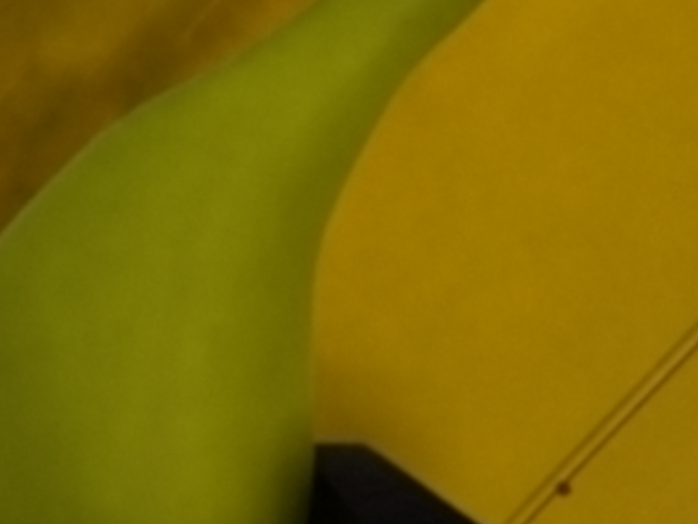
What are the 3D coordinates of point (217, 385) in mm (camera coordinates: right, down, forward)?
(-9, 8, 91)

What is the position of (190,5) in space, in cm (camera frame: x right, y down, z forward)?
(-2.0, -3.2, 16.8)

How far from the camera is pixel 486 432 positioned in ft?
0.706

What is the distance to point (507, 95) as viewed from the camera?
8.63 inches

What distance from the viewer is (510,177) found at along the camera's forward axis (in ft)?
0.716

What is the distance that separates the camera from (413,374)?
217mm

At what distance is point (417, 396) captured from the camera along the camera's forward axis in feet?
0.710

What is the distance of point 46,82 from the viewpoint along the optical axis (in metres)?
0.158

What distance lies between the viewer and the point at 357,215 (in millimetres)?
219

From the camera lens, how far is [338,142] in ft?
0.352

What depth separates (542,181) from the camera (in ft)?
0.714
